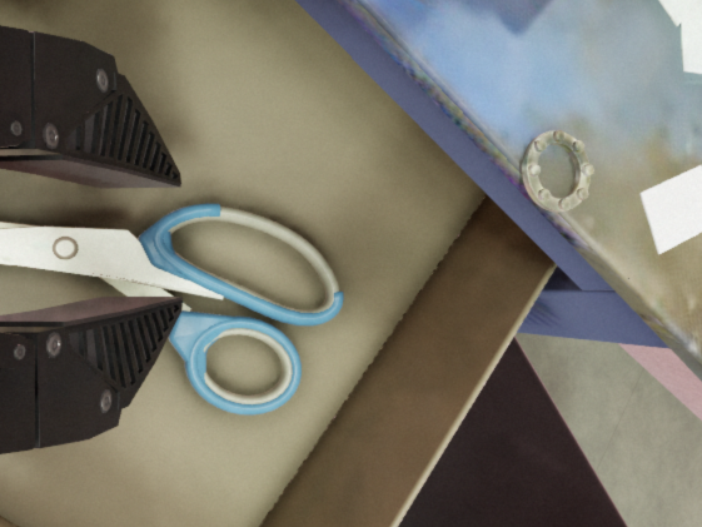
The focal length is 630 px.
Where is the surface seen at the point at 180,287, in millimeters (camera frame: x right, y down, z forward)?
(-66, 9, 245)

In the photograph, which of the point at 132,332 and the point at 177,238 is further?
the point at 177,238

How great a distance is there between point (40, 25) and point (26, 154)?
124 mm

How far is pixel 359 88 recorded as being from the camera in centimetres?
28.7

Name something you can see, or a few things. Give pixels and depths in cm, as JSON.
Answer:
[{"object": "pale studded ring", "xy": [532, 158], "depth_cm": 15.9}, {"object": "blue handled scissors", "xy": [124, 257], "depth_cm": 23.8}]

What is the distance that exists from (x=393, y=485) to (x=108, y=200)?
0.485ft

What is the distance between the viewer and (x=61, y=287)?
9.27 inches

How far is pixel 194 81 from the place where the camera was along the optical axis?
0.844ft

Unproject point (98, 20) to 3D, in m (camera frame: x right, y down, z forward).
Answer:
(-0.097, -0.093, 0.243)

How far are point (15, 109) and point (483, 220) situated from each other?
215 mm

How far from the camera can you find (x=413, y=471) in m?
0.208

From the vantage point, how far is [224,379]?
0.258 meters

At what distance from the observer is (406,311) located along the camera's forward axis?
293 mm

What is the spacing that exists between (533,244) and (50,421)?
179 millimetres

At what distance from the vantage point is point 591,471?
2.570ft

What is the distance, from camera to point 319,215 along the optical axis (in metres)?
0.277

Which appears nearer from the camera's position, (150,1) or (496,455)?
(150,1)

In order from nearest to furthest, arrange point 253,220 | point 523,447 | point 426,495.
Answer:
point 253,220 < point 426,495 < point 523,447
